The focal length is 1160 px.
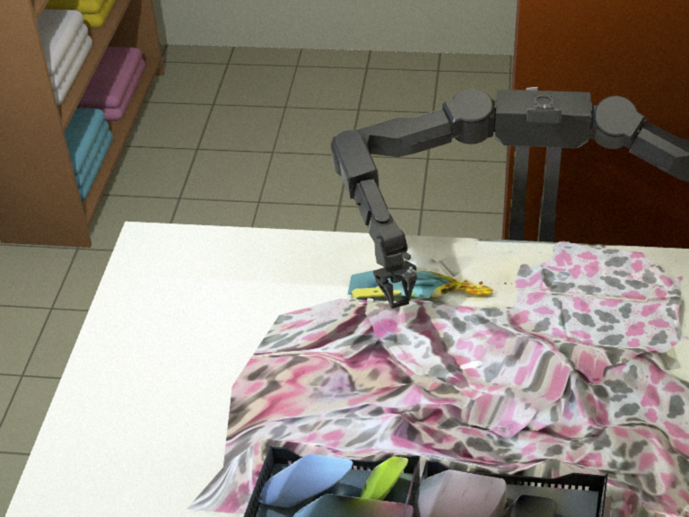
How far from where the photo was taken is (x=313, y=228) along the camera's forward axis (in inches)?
197.98

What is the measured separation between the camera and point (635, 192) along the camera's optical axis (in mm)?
4177

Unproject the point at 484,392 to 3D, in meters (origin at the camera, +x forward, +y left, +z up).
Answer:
(2.935, -0.352, -0.338)

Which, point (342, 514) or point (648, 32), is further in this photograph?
point (648, 32)

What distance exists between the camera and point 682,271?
3302mm

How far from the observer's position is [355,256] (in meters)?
3.408

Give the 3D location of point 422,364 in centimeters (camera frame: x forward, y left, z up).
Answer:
(306.9, -20.7, -28.0)

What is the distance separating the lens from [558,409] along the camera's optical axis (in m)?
2.894

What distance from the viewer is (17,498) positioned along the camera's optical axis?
2814mm

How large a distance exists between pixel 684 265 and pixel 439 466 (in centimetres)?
119.8

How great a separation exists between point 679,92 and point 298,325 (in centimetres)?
161.1

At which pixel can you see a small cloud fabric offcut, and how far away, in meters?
[660, 279], 3.272 meters

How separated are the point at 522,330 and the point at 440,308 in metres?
0.238

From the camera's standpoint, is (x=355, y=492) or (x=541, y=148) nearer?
(x=355, y=492)

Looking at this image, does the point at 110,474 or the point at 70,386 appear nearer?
the point at 110,474

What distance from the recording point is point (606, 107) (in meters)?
3.214

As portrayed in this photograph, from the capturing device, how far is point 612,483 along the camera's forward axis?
264.7cm

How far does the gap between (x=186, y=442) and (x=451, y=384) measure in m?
0.689
